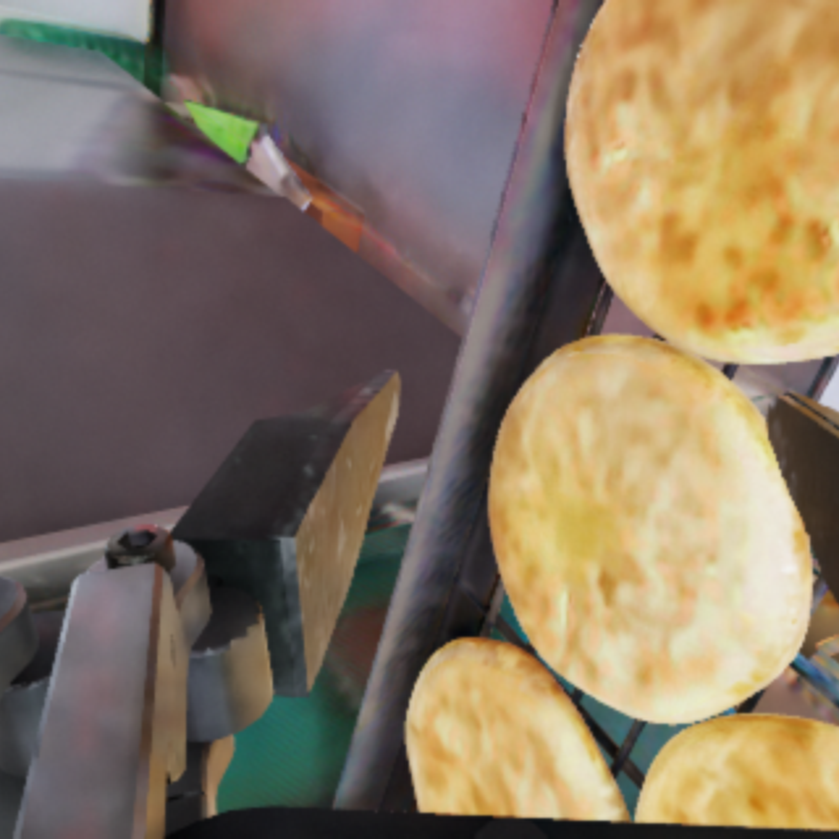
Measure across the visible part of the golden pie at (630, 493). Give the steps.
Physical size ≈ 11.5 cm
Opposite edges: (574, 341), (713, 715)
Size in the image = √((713 - 574)² + (715 - 341)²) = 399 px
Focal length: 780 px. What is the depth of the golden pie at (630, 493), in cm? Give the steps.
Distance = focal length · physical size / size in the image = 780 · 11.5 / 399 = 22.5 cm
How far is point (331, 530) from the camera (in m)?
0.090
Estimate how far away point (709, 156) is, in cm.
19.5
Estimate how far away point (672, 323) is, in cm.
21.1
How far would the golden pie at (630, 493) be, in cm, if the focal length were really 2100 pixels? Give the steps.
Distance = focal length · physical size / size in the image = 2100 · 11.5 / 399 = 60.5 cm
